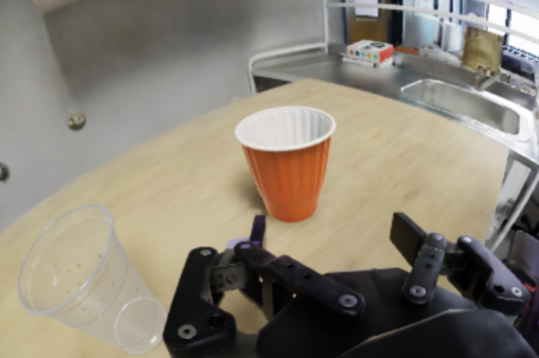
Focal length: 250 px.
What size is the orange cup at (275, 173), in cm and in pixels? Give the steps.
Real span ≈ 12.0 cm
Endpoints: (268, 209), (290, 107)
Span in the image = √((290 − 268)² + (209 − 107)²) = 104 px
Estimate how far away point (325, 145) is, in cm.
22.3
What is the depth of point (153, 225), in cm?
30.7
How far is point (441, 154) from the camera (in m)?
0.361
